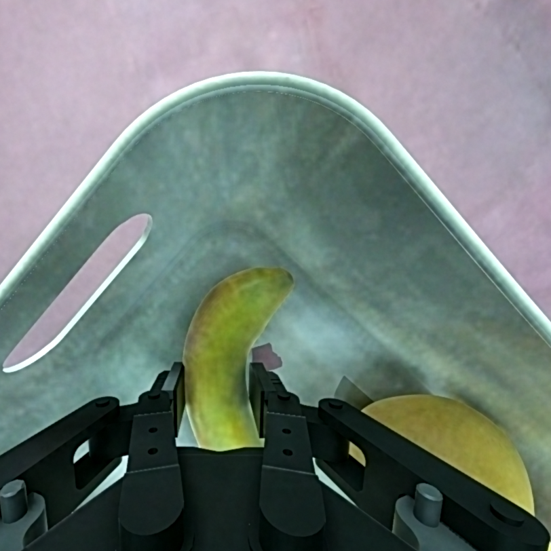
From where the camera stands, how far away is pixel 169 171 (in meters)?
0.073

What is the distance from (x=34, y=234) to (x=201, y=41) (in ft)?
0.480

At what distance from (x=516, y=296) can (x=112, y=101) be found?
19.5 cm

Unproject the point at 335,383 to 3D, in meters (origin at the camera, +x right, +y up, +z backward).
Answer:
(0.033, -0.074, -0.183)

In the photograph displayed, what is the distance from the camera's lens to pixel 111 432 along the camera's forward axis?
0.080 metres

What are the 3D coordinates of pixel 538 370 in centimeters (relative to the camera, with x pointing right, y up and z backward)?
(7.0, -3.0, -9.5)

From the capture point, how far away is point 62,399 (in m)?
0.107

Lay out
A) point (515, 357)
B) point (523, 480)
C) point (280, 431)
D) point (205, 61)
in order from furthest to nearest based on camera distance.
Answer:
point (205, 61)
point (523, 480)
point (515, 357)
point (280, 431)

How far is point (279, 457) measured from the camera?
0.210 feet

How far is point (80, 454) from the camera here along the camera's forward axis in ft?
0.331

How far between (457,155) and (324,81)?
90 millimetres

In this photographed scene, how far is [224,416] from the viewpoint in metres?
0.125

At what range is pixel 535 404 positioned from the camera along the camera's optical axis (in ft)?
0.366

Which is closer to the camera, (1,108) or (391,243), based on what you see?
(391,243)

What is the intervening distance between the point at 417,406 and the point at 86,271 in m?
0.196

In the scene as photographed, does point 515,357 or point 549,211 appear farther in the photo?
point 549,211

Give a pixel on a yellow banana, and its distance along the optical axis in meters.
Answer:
(205, 364), 0.122 meters

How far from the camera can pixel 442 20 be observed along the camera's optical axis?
0.635ft
